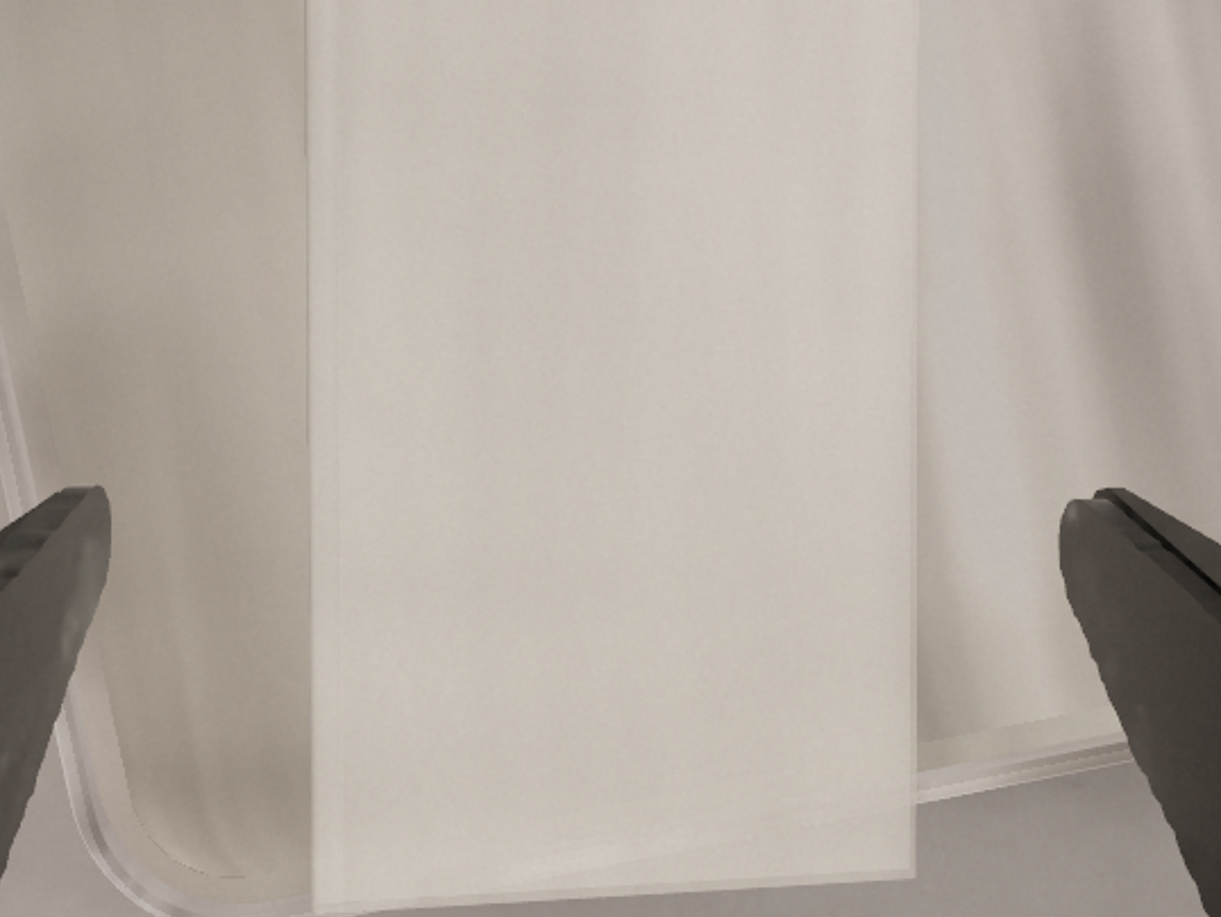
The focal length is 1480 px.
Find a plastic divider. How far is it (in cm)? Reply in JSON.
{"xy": [647, 298], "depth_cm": 13.0}
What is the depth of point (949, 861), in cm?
22.9
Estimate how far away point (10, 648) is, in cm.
8.8
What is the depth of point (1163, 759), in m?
0.09
